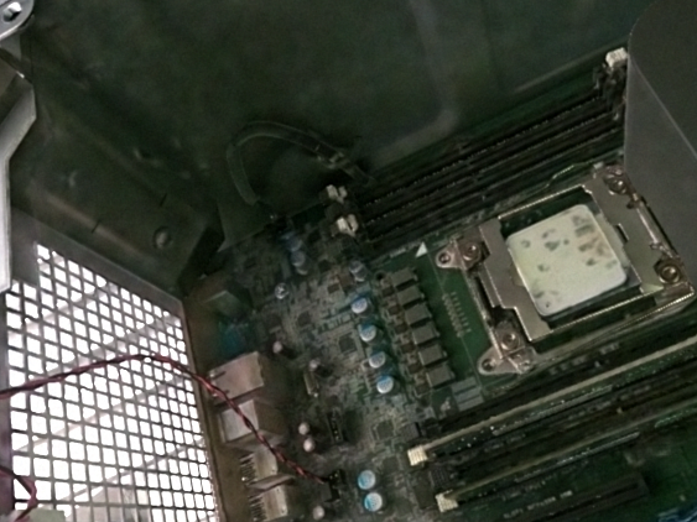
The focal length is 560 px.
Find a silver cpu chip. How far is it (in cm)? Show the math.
Pixel: (581, 257)
Edge pixels: (549, 217), (588, 306)
Size in the image = √((588 − 549)² + (306 − 217)²) = 97 px
Actual size ≈ 4.3 cm
Depth = focal length × actual size / size in the image = 560 × 4.3 / 97 = 24.8 cm
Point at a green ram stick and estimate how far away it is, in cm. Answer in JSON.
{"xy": [546, 407], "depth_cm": 21.2}
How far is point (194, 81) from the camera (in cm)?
21.2
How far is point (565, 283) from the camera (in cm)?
23.7
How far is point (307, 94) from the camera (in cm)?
23.9
